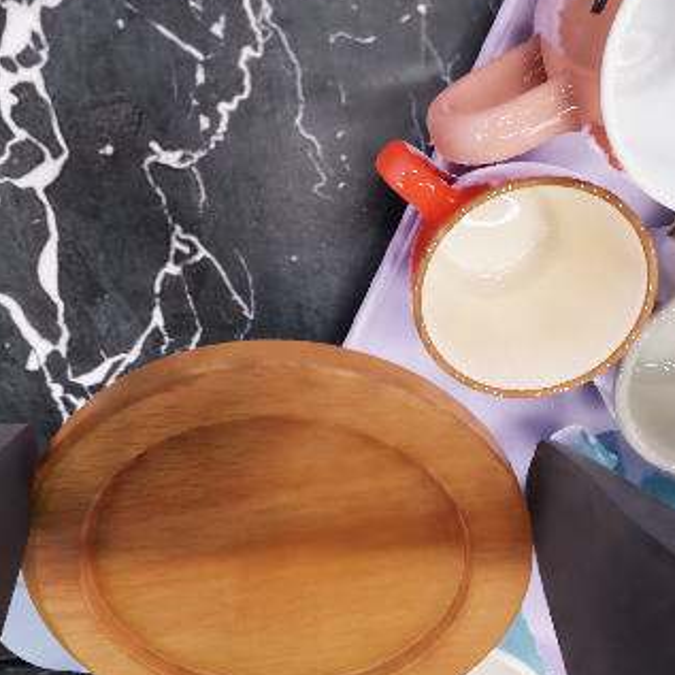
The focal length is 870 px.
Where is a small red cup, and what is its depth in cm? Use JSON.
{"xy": [527, 301], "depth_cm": 27.5}
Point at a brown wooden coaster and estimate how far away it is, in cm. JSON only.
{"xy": [169, 556], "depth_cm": 15.5}
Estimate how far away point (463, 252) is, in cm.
28.1
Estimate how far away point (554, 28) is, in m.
0.213
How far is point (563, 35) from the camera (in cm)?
20.3
